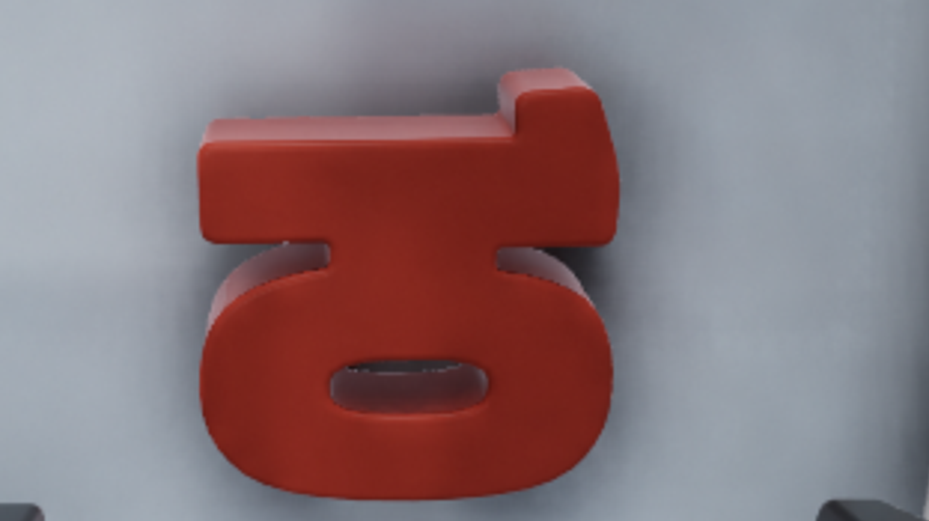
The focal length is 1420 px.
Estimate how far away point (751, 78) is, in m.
0.134
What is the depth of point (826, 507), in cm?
10.6
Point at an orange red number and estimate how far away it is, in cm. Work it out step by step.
Position in the image: (528, 412)
Opposite edges: (407, 116), (412, 499)
Size in the image = sqrt((412 - 407)^2 + (499 - 116)^2) = 383 px
Real size ≈ 3.6 cm
Depth = focal length * real size / size in the image = 1420 * 3.6 / 383 = 13.3 cm
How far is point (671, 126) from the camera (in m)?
0.135
